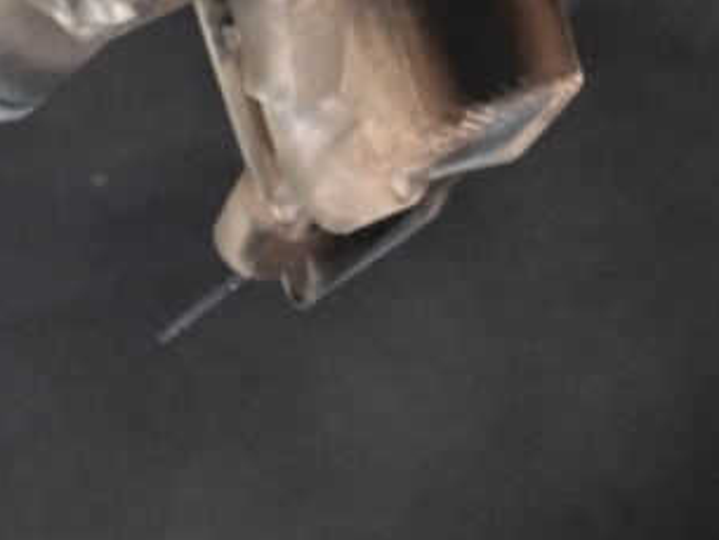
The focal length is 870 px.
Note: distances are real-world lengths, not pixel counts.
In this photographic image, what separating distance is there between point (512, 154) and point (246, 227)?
0.137 feet

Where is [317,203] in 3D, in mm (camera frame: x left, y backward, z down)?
(5, -98, -8)

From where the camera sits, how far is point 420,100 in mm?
92

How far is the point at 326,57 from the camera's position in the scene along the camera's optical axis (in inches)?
3.62

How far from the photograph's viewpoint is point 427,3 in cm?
9.4

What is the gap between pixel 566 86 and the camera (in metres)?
0.117

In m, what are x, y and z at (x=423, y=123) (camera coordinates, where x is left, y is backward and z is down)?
(-0.007, -0.093, -0.016)

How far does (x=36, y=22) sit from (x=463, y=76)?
4.6 cm

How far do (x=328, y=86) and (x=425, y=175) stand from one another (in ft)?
0.053

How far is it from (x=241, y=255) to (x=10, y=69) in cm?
4.0

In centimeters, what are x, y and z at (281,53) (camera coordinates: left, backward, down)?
(0.8, -9.1, -2.3)

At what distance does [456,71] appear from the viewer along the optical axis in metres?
0.097

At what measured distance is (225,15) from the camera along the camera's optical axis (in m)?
0.103

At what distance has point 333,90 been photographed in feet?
0.309

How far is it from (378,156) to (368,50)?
0.038 feet

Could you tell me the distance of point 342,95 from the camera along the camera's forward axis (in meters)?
0.094

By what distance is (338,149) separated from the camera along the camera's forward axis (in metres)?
0.095
